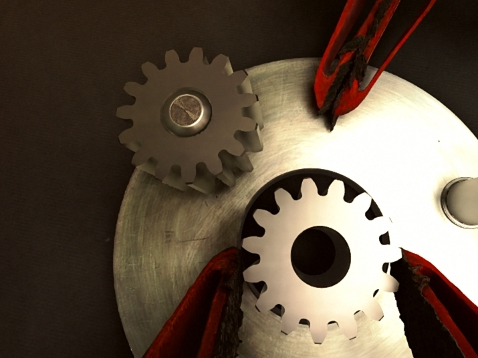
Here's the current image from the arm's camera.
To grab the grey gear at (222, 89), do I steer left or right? Left.
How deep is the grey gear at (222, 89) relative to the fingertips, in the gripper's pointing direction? 1.7 centimetres.
